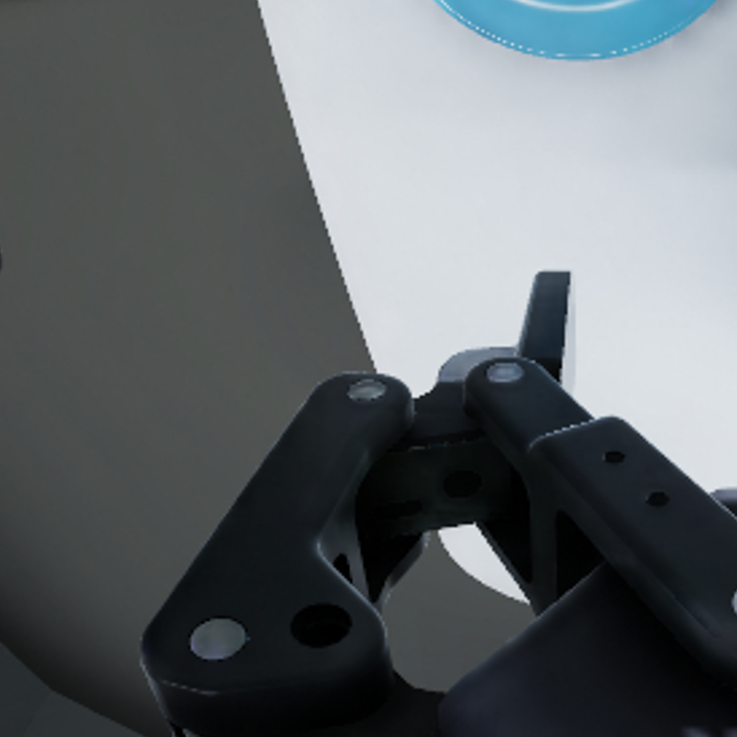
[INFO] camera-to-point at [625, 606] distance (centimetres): 8
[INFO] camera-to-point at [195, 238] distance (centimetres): 156
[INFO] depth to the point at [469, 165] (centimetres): 26
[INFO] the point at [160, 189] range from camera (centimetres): 151
